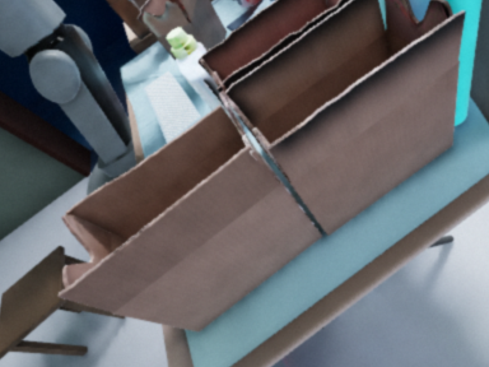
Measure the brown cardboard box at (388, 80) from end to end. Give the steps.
True size ≈ 20.8 cm
Opposite edges: (275, 163), (463, 26)
Apparent size = √((463 - 275)² + (163 - 26)²) = 233 px
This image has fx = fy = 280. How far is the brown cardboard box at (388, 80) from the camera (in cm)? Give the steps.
Distance from the camera = focal length · true size / apparent size = 280 · 20.8 / 233 = 25.0 cm
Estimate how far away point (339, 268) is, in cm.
35.0
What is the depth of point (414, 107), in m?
0.291
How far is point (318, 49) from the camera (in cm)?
32.9
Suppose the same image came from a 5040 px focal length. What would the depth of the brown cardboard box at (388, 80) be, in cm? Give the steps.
Distance from the camera = focal length · true size / apparent size = 5040 · 20.8 / 233 = 449.9 cm
